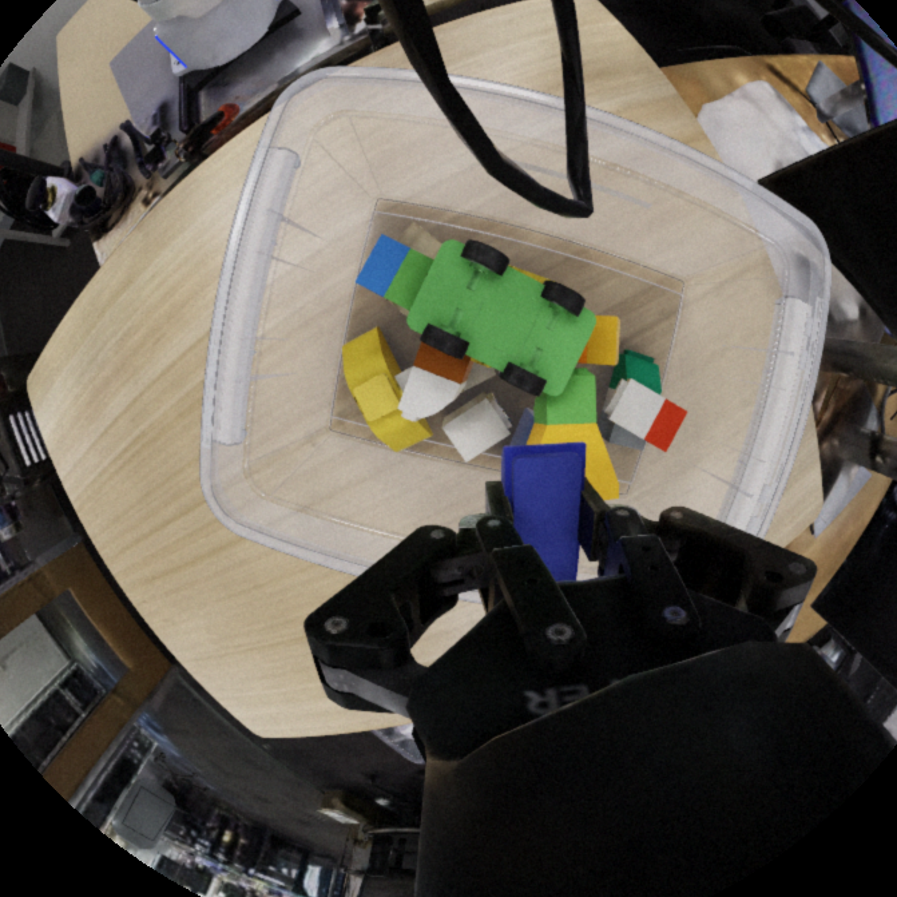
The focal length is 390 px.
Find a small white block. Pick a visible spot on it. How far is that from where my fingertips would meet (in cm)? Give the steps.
Where the fingertips would meet: at (536, 499), depth: about 16.5 cm
Small white block: at (484, 409), depth: about 27.4 cm
Forward = object depth - fingertip depth = 27.4 - 16.5 = 10.9 cm
Right of the fingertips: about -1.6 cm
Down from the fingertips: about -3.6 cm
Distance = sqrt(forward^2 + right^2 + down^2) = sqrt(10.9^2 + (-1.6)^2 + (-3.6)^2) = 11.6 cm
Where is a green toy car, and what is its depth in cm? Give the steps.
Pixel: (480, 298)
Edges: (425, 278), (580, 355)
Span in the image = sqrt((580 - 425)^2 + (355 - 278)^2) = 173 px
Actual span: about 9.4 cm
Distance from the camera = focal length * actual span / span in the image = 390 * 9.4 / 173 = 21.2 cm
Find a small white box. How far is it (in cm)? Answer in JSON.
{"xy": [72, 206], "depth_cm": 31.6}
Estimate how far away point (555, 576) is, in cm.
14.6
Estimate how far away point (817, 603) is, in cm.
39.0
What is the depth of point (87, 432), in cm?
32.8
